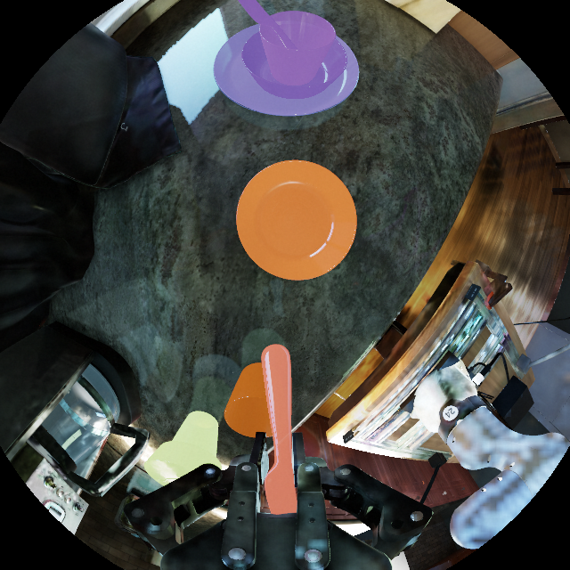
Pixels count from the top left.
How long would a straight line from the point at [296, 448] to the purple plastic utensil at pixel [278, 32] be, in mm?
365

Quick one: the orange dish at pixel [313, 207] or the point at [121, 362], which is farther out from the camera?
point at [121, 362]

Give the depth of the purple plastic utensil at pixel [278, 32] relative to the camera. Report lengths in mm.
127

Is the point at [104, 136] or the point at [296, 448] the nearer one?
point at [296, 448]

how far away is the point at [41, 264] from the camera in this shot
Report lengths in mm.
218

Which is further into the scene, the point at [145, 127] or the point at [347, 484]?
point at [145, 127]

